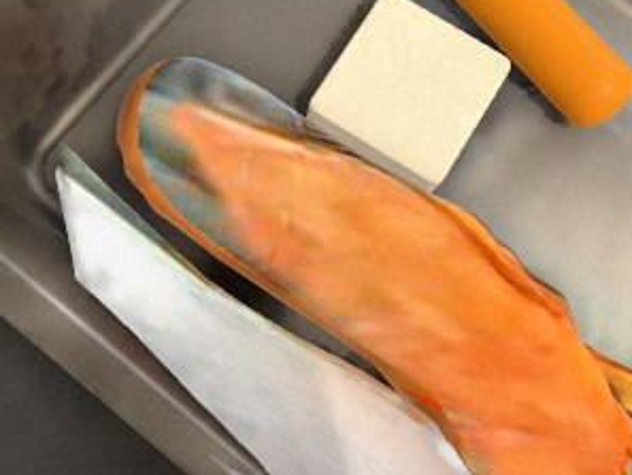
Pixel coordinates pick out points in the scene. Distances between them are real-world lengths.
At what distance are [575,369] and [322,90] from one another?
0.095m

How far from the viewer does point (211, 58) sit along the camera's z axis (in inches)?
7.85

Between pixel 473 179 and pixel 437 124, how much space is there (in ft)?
0.075

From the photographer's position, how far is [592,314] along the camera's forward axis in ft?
0.640

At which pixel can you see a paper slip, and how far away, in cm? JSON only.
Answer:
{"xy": [260, 390], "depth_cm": 15.2}

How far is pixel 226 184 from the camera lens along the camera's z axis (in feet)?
0.579

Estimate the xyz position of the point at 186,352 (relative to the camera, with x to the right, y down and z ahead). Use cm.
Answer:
(-2.9, 2.6, 15.0)

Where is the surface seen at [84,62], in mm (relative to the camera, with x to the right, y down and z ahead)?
(-65, -49, 186)

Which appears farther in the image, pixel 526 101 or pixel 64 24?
pixel 526 101

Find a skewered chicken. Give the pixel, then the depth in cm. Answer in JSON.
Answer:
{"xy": [275, 207], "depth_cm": 17.6}

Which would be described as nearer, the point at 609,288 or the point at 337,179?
the point at 337,179

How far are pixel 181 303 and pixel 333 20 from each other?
99mm

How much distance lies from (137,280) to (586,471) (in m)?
0.116

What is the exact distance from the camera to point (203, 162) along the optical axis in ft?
0.581

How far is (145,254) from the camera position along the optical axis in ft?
0.568

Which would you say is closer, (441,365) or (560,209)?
(441,365)

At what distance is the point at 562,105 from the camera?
0.195 metres

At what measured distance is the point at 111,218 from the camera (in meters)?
0.176

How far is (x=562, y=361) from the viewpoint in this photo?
16.7 centimetres
